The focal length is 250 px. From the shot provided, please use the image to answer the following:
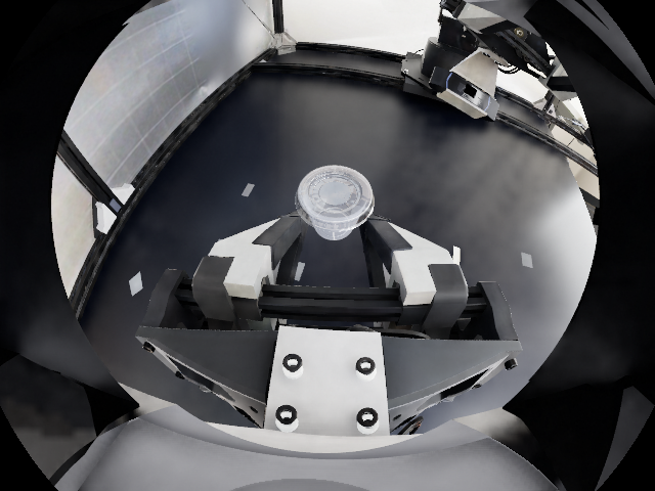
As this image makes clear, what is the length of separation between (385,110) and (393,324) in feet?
1.24

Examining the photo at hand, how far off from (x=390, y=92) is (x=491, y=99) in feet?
0.78

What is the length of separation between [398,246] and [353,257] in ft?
0.47

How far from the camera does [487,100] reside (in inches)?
8.28

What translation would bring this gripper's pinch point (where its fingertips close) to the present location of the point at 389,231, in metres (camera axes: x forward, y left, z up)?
(-0.049, -0.025, -0.015)

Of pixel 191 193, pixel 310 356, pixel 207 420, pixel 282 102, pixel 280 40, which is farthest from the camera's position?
pixel 280 40

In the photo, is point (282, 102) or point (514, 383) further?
point (282, 102)

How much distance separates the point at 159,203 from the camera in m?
0.28

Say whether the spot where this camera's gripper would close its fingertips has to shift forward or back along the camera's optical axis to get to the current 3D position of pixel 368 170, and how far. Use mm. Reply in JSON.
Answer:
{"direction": "forward", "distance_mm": 131}

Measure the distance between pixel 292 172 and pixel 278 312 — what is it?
23.4 cm

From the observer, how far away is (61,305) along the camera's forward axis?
0.009 meters

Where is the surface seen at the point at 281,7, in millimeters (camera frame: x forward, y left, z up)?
(415, 113, 588)

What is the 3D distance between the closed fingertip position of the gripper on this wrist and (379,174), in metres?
0.15

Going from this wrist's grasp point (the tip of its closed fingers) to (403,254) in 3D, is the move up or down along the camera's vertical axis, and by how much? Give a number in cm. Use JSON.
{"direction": "down", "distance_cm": 2.6}

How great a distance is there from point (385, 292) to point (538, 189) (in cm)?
40.0

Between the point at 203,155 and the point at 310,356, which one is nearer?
the point at 310,356

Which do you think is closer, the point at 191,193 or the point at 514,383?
the point at 514,383

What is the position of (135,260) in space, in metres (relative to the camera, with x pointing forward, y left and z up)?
(0.238, 0.228, -0.018)

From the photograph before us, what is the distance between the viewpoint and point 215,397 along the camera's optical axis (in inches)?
7.00

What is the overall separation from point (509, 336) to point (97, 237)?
400 millimetres

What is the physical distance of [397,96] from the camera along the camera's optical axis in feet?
1.30

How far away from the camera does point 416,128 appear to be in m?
0.35

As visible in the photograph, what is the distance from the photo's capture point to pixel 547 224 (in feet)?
0.89

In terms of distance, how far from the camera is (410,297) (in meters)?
0.08

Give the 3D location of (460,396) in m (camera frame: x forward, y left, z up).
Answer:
(0.178, -0.121, -0.138)

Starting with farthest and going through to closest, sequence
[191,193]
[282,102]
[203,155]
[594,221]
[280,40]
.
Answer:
[280,40]
[282,102]
[203,155]
[191,193]
[594,221]

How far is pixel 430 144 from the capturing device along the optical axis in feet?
1.08
